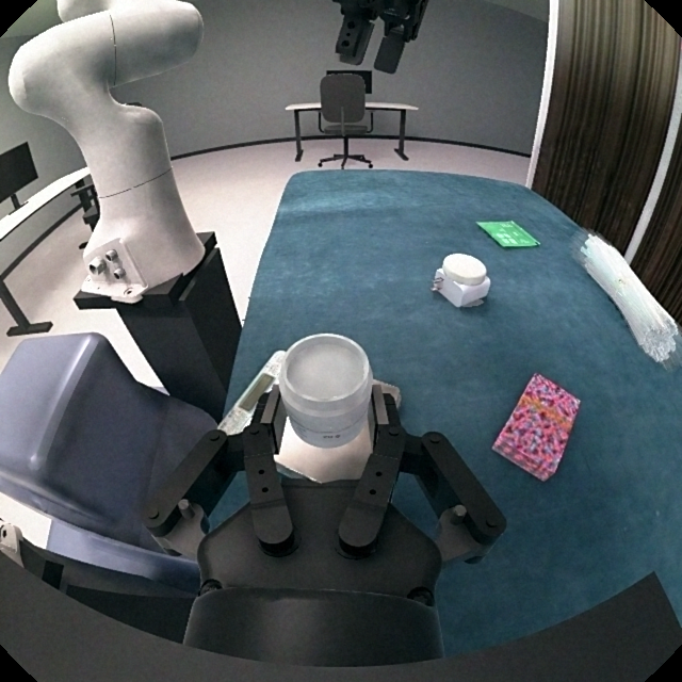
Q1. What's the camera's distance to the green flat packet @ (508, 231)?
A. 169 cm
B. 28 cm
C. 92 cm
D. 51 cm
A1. D

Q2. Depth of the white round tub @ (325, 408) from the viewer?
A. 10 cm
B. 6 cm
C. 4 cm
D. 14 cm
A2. D

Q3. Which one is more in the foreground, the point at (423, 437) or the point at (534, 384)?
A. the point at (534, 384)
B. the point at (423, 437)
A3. B

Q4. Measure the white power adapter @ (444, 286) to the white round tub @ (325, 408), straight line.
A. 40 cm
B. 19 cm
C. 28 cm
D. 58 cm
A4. C

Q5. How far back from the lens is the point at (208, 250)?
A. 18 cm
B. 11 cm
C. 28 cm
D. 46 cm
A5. D

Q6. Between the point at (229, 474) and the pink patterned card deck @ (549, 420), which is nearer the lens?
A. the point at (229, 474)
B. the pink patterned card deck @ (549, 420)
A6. A

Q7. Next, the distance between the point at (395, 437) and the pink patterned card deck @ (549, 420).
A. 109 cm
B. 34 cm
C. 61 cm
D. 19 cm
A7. D

